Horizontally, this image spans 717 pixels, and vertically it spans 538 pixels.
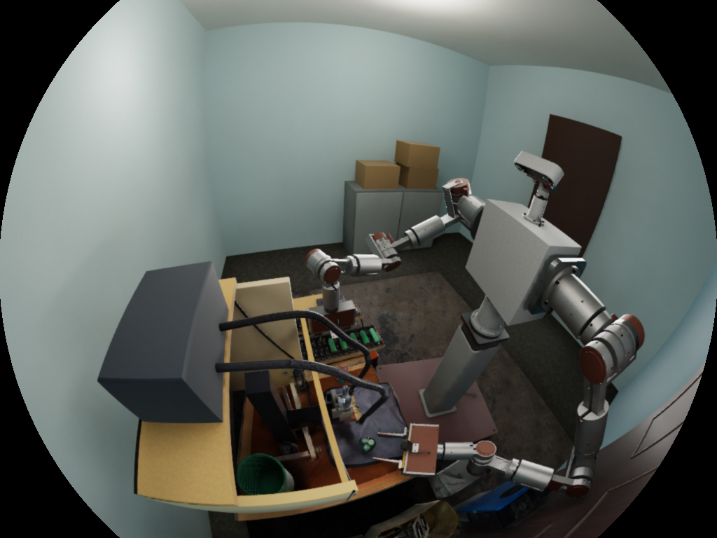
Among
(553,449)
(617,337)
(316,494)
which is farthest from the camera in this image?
(553,449)

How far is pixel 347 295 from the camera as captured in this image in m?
2.32

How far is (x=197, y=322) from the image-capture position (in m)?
0.27

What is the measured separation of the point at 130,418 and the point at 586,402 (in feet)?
4.68

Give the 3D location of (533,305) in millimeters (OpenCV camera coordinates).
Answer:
(427, 88, 497)

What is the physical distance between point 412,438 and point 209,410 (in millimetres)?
541

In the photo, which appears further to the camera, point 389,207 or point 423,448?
point 389,207

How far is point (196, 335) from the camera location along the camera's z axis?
25.8 cm

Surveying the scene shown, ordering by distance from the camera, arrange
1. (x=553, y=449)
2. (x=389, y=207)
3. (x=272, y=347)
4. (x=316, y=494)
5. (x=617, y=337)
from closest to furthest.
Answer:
(x=316, y=494) → (x=617, y=337) → (x=272, y=347) → (x=553, y=449) → (x=389, y=207)

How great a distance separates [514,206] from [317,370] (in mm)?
720

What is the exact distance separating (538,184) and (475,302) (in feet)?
6.58

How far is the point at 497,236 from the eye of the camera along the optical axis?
0.63m

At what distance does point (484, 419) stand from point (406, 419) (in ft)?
1.47

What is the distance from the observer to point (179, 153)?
1.33 m

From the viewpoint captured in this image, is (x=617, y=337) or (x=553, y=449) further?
(x=553, y=449)

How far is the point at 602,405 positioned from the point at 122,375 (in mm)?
817

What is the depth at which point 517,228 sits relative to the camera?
0.55 m

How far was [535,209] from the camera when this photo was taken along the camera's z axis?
21.14 inches

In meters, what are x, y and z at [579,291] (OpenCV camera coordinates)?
(0.496, 0.051, 0.399)

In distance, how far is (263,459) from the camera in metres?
0.46

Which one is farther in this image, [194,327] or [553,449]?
[553,449]

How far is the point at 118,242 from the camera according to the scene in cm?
69.4

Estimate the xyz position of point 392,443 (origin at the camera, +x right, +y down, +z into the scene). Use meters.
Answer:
(0.101, 0.520, 0.610)
